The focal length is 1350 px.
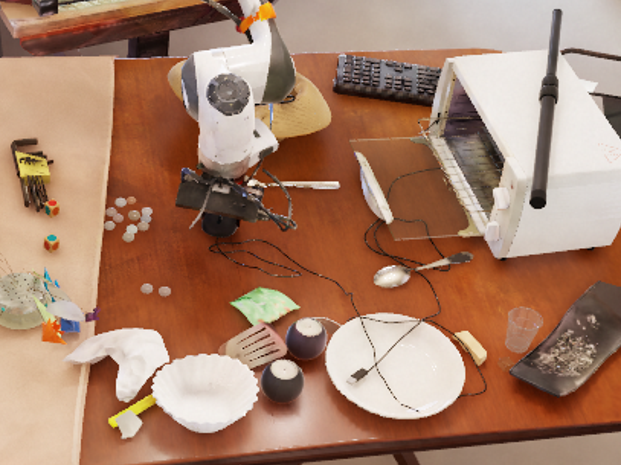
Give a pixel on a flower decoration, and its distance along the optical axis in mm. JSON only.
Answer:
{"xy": [22, 301], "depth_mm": 2098}

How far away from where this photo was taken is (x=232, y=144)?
6.900ft

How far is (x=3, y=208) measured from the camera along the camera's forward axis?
232.9cm

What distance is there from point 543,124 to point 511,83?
15.2 centimetres

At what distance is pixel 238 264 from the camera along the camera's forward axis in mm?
2282

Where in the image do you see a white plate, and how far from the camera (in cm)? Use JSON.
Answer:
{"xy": [431, 368], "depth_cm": 216.7}

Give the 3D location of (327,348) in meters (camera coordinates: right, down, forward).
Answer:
(0.026, 0.183, 2.135)

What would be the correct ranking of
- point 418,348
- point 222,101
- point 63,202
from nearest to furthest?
point 222,101 < point 418,348 < point 63,202

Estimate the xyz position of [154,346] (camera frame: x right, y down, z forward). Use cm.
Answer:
(-23.9, 17.6, 206.5)

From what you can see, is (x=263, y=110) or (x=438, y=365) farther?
(x=263, y=110)

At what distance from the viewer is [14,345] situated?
6.892 ft

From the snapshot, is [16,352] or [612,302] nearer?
[16,352]

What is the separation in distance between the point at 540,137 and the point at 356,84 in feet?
1.691

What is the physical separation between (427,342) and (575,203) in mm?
361

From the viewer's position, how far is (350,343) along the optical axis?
2.174m

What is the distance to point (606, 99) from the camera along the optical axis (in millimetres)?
3642

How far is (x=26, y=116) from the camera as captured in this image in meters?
2.521

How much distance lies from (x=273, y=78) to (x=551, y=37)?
0.638m

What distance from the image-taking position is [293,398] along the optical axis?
6.767 feet
